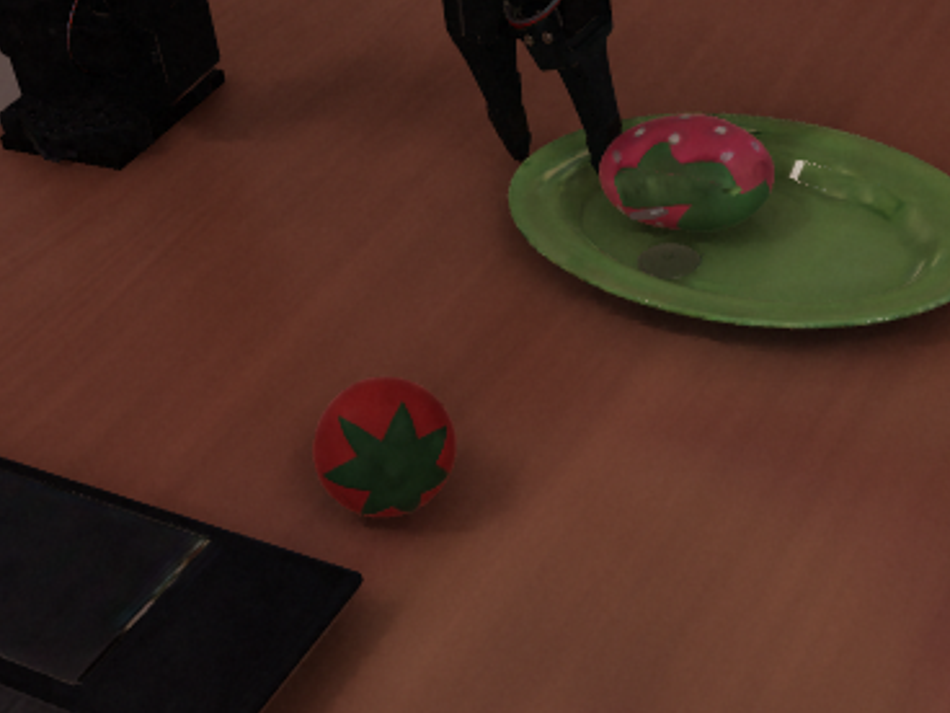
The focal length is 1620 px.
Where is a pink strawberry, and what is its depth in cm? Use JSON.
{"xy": [651, 156], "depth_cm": 70.6}
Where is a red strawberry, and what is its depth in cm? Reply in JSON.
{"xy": [375, 443], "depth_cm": 57.7}
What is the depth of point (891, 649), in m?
0.535
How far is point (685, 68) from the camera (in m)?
0.854
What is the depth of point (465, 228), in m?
0.758
